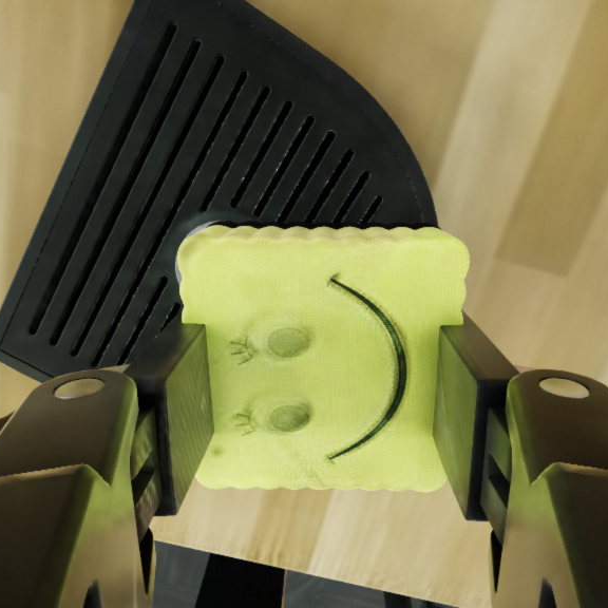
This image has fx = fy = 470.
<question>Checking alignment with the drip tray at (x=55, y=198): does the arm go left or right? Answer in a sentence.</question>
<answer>That's left.</answer>
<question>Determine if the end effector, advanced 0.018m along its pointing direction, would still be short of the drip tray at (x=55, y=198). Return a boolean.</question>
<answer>true</answer>
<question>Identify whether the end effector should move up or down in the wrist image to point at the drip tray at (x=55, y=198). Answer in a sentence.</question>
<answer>Head up to aim at the drip tray at (x=55, y=198).</answer>
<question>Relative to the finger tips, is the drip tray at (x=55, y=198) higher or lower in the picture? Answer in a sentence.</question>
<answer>The drip tray at (x=55, y=198) is higher in the picture.</answer>
